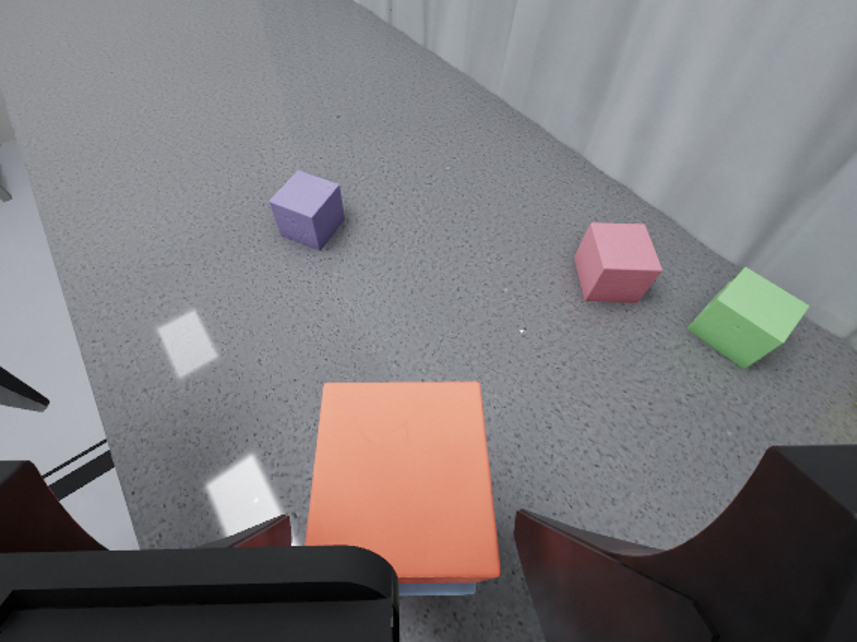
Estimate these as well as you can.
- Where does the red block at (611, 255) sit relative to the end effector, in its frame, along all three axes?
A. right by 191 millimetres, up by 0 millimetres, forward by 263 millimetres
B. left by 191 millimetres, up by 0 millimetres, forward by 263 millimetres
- A
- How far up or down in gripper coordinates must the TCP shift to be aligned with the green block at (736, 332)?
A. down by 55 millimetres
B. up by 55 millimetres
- A
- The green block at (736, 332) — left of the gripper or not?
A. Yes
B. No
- B
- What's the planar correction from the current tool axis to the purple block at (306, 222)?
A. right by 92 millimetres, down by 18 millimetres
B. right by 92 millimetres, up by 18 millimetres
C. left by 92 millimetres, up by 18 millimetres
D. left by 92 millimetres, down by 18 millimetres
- C
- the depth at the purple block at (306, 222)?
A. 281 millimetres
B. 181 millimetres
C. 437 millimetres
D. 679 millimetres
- C
